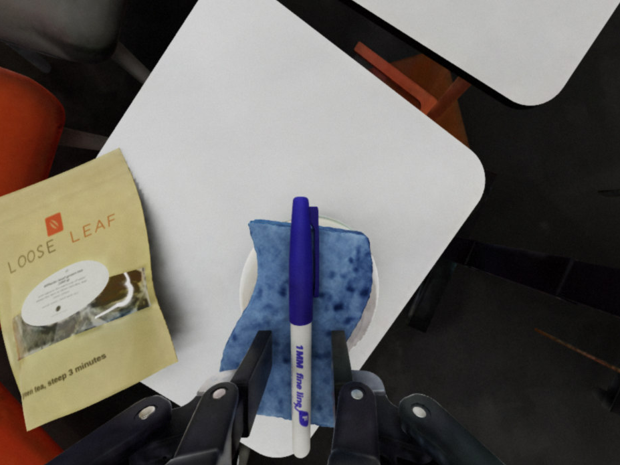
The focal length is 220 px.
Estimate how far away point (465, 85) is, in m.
0.459
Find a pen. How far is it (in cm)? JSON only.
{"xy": [297, 401], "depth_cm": 11.2}
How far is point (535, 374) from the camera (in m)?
0.887
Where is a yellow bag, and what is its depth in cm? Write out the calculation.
Pixel: (64, 241)
Edges: (46, 179), (106, 398)
Size in pixels = sqrt((106 - 46)**2 + (398 - 179)**2) = 227 px
Physical size ~ 22.0 cm
Depth = focal length * physical size / size in pixels = 220 * 22.0 / 227 = 21.3 cm
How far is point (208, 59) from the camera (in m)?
0.222
